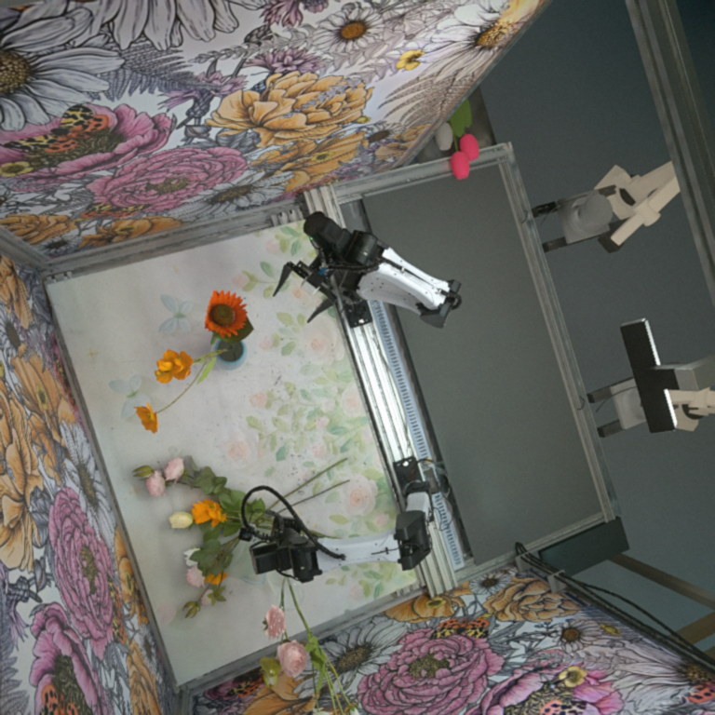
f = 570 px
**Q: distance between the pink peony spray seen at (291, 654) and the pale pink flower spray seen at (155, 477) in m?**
0.56 m

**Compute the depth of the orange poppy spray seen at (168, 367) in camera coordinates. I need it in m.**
1.16 m

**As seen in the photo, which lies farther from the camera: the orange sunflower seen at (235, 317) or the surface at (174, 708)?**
the surface at (174, 708)

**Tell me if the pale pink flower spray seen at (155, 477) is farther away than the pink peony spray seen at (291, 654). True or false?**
true

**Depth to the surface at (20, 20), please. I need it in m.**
0.64 m

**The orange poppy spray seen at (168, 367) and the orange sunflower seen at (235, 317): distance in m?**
0.17 m

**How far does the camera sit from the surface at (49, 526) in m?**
1.06 m

